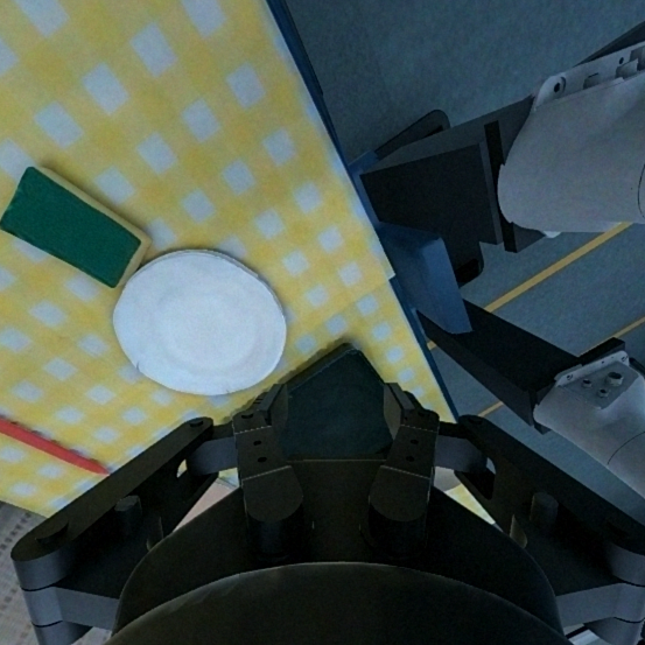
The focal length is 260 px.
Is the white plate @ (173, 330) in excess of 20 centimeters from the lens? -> yes
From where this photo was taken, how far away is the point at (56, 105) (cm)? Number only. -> 26.3
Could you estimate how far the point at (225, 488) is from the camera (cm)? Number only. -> 47.6
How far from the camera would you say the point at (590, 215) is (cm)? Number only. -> 27.3
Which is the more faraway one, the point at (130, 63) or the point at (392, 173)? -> point at (392, 173)
